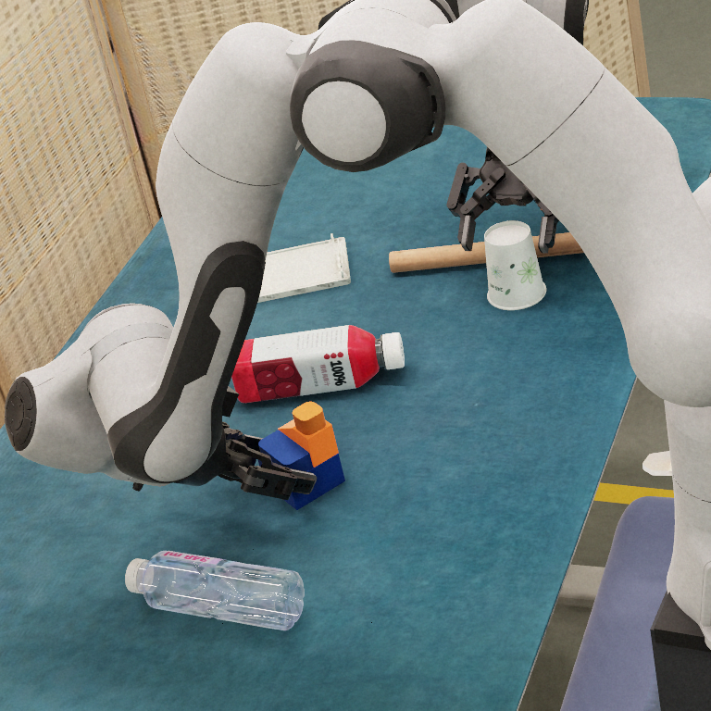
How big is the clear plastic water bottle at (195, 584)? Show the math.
True size ~ 17.2 cm
Endpoints: (137, 575), (303, 603)
Size in pixels = sqrt((303 - 137)**2 + (603 - 575)**2) = 168 px
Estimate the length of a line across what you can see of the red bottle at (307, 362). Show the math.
True size ~ 7.2 cm
Endpoints: (303, 331), (312, 394)
Size in pixels = sqrt((312 - 303)**2 + (394 - 331)**2) = 64 px
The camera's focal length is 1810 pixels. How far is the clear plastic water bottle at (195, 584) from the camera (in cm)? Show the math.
Distance from the camera = focal length * true size / size in pixels = 1810 * 17.2 / 168 = 185.3 cm
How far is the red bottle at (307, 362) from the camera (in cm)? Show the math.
Distance from the camera = focal length * true size / size in pixels = 1810 * 7.2 / 64 = 203.6 cm
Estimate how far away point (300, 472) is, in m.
1.845
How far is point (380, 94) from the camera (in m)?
1.363
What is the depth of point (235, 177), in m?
1.491
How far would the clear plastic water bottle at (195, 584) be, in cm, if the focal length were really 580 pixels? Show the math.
Distance from the camera = focal length * true size / size in pixels = 580 * 17.2 / 168 = 59.4 cm
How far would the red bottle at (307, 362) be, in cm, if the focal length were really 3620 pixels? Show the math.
Distance from the camera = focal length * true size / size in pixels = 3620 * 7.2 / 64 = 407.2 cm
